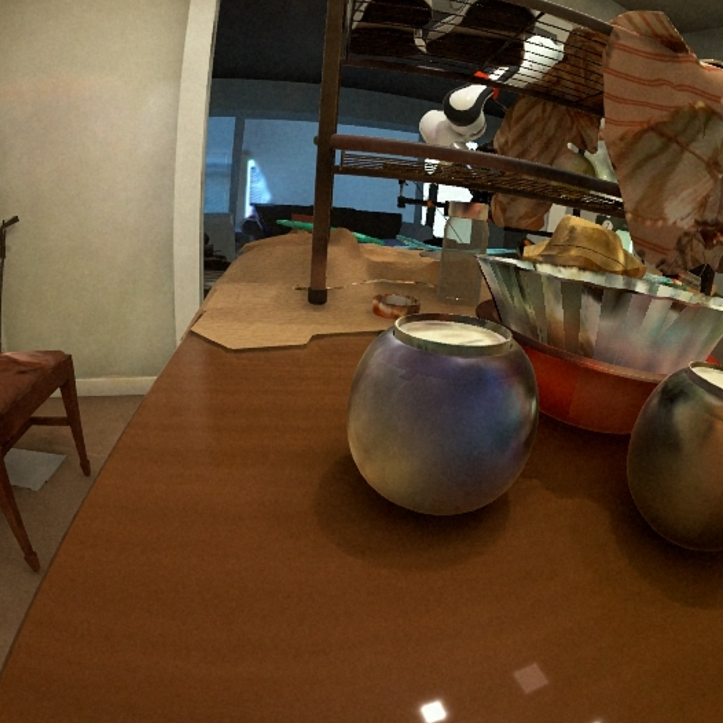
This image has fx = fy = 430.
As the crow flies, the candle holder near column 451, row 436 to the spot at column 90, row 326 is 202 centimeters.
From the lens, the candle holder near column 451, row 436 is about 11 centimeters away.
From where the picture was taken, the clear jar near column 466, row 226 is about 40 centimeters away.
